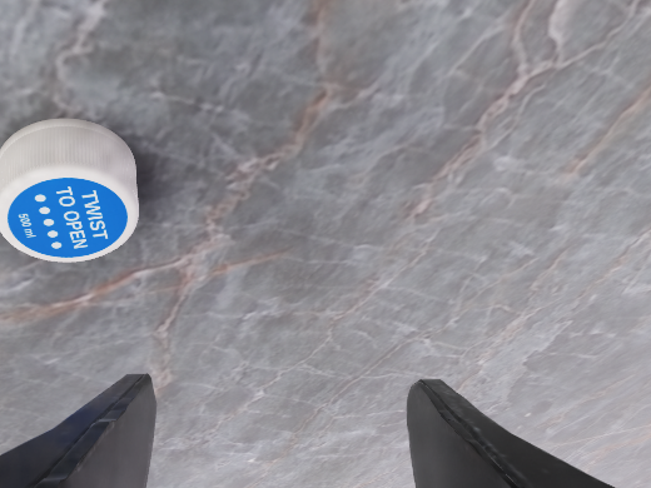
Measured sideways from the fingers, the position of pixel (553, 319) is 10.0 centimeters to the right.
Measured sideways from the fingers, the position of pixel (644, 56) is 8.8 centimeters to the right.
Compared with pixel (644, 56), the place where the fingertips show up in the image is lower.
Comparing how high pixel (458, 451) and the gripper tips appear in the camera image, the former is lower.
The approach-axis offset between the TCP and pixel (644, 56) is 7.3 centimeters.
